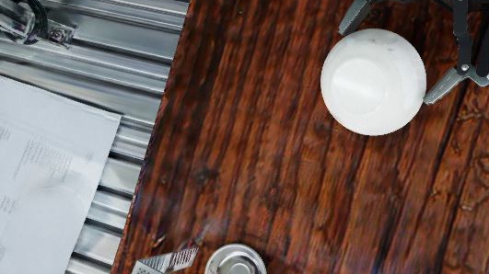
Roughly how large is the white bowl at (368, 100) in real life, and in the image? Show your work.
Actual span ≈ 9.5 cm
Edges: (373, 28), (373, 135)
Span in pixels = 135 − 28 = 107 px
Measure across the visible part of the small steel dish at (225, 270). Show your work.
Actual span ≈ 6.4 cm
Edges: (204, 273), (266, 273)
Span in pixels = 266 − 204 = 62 px
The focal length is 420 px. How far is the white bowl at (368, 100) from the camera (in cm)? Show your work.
Distance from the camera = focal length × actual span ÷ span in pixels = 420 × 9.5 ÷ 107 = 37.3 cm
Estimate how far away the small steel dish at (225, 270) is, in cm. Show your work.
Distance from the camera = focal length × actual span ÷ span in pixels = 420 × 6.4 ÷ 62 = 43.4 cm
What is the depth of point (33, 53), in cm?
53.0
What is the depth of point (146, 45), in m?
0.50
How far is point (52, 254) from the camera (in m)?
0.48
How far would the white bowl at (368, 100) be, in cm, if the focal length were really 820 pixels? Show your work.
Distance from the camera = focal length × actual span ÷ span in pixels = 820 × 9.5 ÷ 107 = 72.8 cm
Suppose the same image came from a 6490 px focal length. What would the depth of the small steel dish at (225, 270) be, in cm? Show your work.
Distance from the camera = focal length × actual span ÷ span in pixels = 6490 × 6.4 ÷ 62 = 669.9 cm
